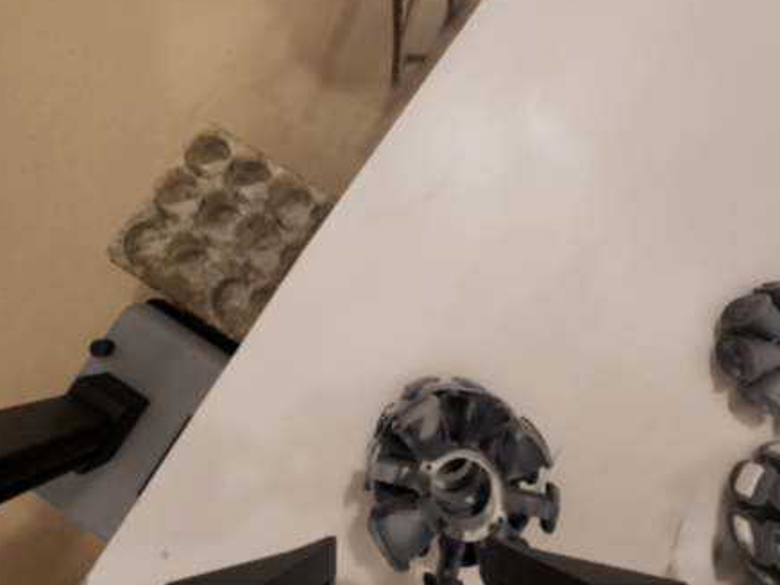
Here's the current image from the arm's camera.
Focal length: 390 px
**Question:** You're trying to reach the spot at pixel (476, 426). Move left or right?
**Answer:** Easy: right.

**Question:** Suppose you drive the end effector forward by 5 centimeters. Would you still come up short of the spot at pixel (771, 308)? Return a boolean.
**Answer:** true

**Question:** By how much, and which way, is the spot at pixel (771, 308) off to the side of the gripper? Round it.
**Answer:** Roughly 22 centimeters to the right for the spot at pixel (771, 308).

**Question:** Side of the spot at pixel (494, 471) with respect to the end effector: left or right?
**Answer:** Right, as far as I can tell.

**Question:** i need the depth for the spot at pixel (476, 426)
Round it.
**Answer:** Around 18 centimeters.

**Question:** Identify whether the end effector should move up or down in the wrist image to point at the spot at pixel (771, 308).
**Answer:** Up.

